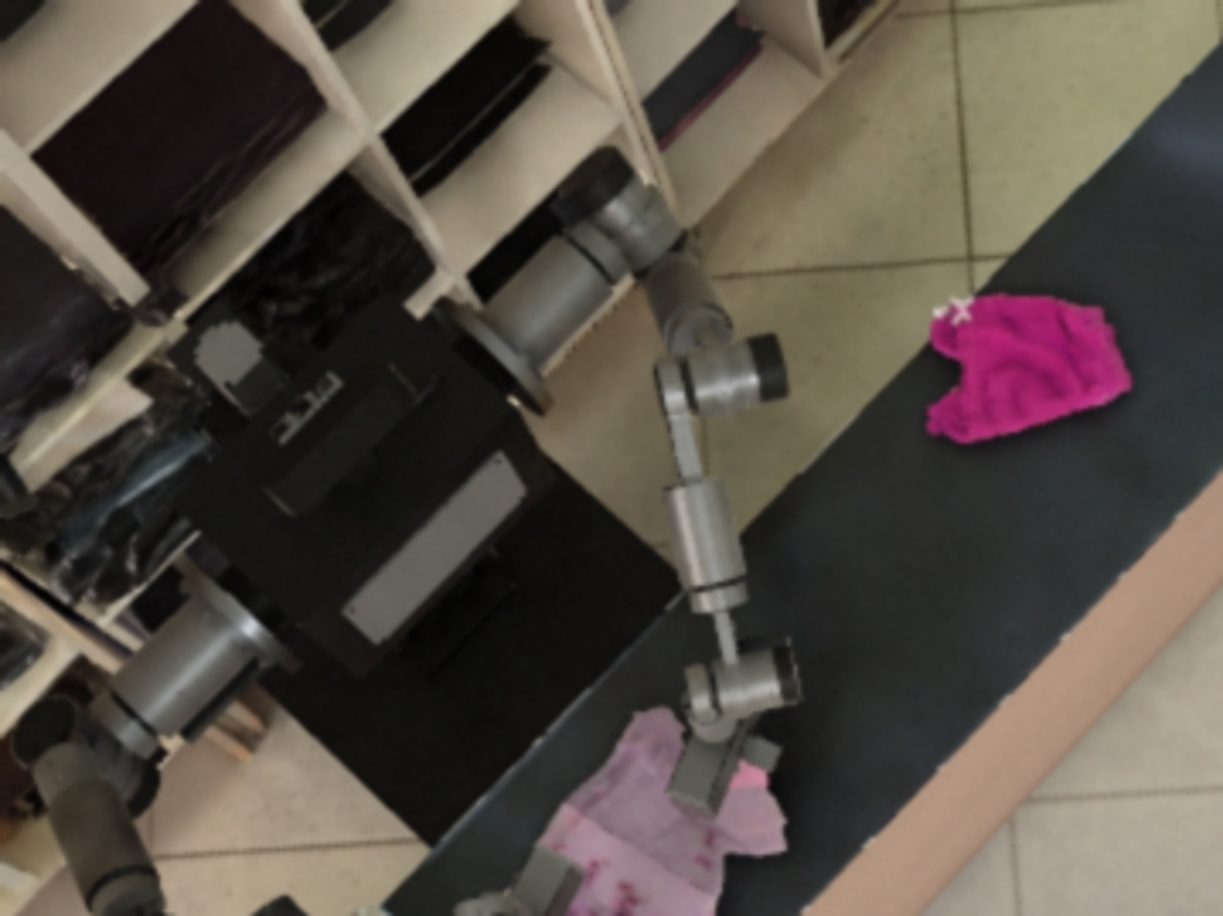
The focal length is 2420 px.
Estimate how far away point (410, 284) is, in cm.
305.7
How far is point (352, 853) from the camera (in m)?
3.58
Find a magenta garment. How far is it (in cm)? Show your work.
Location: (1013, 376)
Opposite edges: (964, 369), (1127, 369)
Size in pixels = 1127 - 964 = 163 px
Actual size ≈ 17.5 cm
Depth = focal length * actual size / size in pixels = 2420 * 17.5 / 163 = 259.8 cm
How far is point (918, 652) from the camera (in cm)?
255.1
